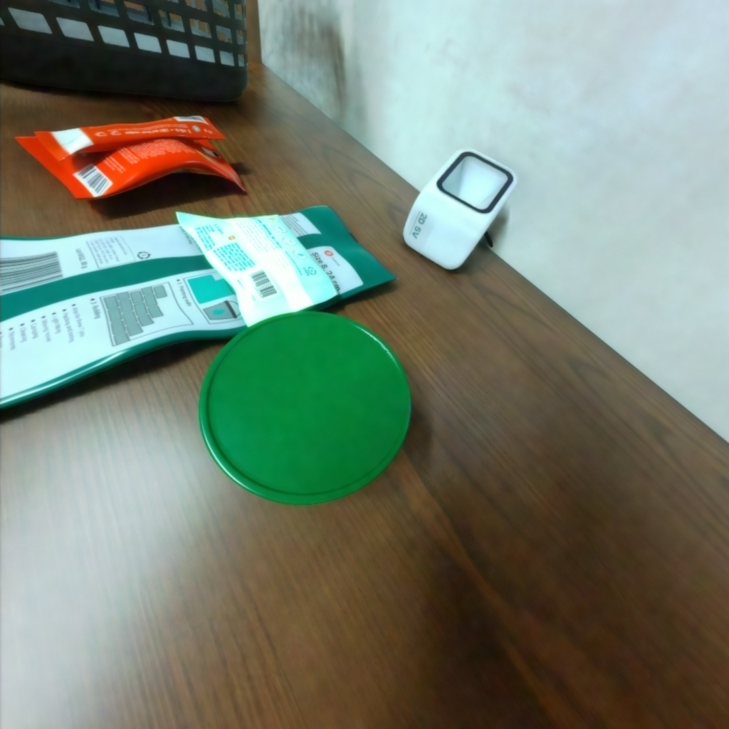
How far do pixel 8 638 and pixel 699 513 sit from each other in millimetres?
436

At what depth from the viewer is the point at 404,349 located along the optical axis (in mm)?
205

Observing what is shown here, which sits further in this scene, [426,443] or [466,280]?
[466,280]

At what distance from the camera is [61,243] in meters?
0.161

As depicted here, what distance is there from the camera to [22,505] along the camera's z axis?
101mm

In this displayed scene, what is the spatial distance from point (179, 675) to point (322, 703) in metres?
0.059

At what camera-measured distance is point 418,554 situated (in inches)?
5.02

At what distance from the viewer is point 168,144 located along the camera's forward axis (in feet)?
0.725

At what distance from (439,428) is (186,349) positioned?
192mm

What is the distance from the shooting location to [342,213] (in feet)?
0.994

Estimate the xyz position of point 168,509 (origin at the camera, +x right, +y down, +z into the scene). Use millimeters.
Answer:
(-98, 73, 112)

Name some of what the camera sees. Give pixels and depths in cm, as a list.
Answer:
- light teal packet (269,280): 16.6 cm
- red snack packet (134,164): 20.1 cm
- white barcode scanner (463,196): 30.3 cm

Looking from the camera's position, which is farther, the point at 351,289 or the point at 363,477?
the point at 351,289

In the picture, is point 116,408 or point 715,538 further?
point 715,538

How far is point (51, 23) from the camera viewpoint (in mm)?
249

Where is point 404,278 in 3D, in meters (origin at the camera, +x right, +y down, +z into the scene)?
(0.047, -0.101, 0.261)

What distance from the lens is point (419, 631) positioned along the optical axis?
0.111 m

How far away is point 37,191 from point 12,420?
22.2 centimetres
